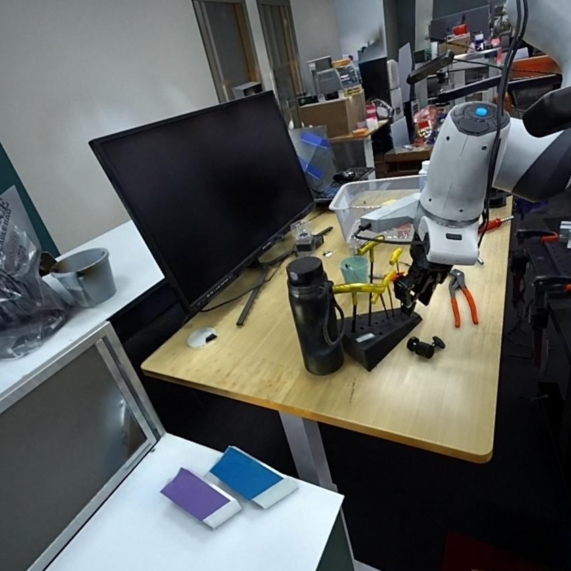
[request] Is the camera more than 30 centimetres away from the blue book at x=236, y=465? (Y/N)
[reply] Y
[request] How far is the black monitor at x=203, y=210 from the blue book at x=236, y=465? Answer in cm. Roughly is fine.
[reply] Somewhere around 61 centimetres.
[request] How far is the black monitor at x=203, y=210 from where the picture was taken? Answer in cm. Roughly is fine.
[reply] About 101 centimetres from the camera.
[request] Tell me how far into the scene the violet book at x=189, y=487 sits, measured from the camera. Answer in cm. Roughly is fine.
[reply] The violet book at x=189, y=487 sits about 71 centimetres away.
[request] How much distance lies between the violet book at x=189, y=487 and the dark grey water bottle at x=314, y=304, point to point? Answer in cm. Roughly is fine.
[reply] Roughly 39 centimetres.
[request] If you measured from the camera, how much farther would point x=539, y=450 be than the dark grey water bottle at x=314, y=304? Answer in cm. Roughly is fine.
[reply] The gap is 65 centimetres.
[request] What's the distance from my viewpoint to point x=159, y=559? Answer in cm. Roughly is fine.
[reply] Looks like 65 centimetres.
